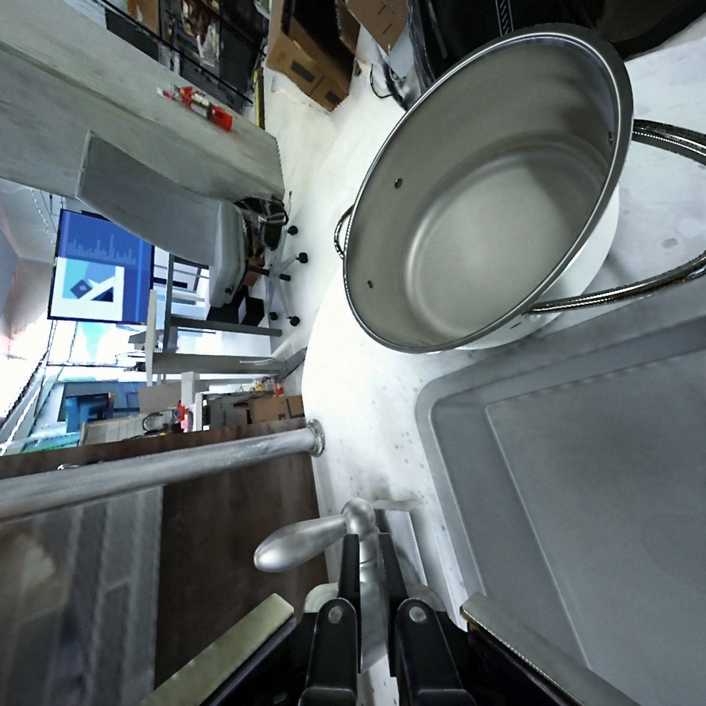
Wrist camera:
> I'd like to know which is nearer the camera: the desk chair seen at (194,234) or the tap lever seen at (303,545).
tap lever
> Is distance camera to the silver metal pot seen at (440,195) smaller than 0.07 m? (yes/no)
No.
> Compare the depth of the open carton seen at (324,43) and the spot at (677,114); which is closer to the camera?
spot at (677,114)
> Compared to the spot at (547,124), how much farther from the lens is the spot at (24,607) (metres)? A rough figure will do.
0.03
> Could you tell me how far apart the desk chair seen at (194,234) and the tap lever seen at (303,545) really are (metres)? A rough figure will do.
1.71
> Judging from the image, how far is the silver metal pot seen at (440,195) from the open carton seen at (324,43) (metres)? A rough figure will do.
1.77
